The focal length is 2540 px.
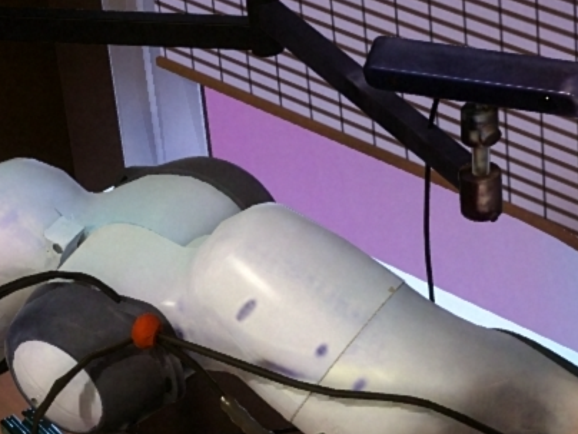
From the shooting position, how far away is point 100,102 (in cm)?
317.8

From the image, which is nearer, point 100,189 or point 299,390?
point 299,390

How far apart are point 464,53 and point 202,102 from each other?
49.24 inches

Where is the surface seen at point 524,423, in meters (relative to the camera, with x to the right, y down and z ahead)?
(0.146, 0.128, 1.571)

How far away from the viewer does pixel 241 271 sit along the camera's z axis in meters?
1.509

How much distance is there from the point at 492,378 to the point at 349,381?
0.306ft

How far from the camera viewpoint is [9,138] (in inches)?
125.82

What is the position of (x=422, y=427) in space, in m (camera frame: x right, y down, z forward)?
(0.079, 0.125, 1.502)

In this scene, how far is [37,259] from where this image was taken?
1618 millimetres

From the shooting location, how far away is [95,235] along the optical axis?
1.604 metres

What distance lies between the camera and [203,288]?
59.92 inches

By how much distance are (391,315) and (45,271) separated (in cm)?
24.7

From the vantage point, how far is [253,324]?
150.6 centimetres

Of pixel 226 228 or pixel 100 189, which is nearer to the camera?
pixel 226 228

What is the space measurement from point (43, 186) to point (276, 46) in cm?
63.5

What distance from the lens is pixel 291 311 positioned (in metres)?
1.499

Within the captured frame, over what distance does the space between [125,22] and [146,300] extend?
75.5 cm

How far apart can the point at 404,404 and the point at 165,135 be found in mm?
1635

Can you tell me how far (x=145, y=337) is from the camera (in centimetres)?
150.9

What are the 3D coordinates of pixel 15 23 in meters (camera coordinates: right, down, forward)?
(-0.247, -0.174, 2.291)
